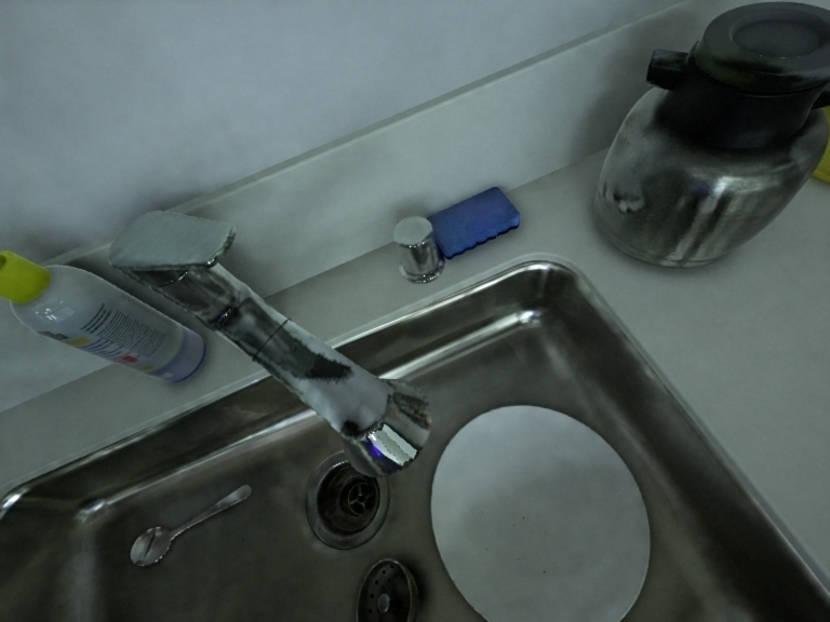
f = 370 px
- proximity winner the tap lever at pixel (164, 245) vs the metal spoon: The tap lever.
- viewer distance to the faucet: 0.190 metres.
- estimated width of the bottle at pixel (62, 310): 0.065 metres.
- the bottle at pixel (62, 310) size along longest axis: 0.163 metres.
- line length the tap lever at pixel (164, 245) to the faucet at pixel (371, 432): 0.205 metres.
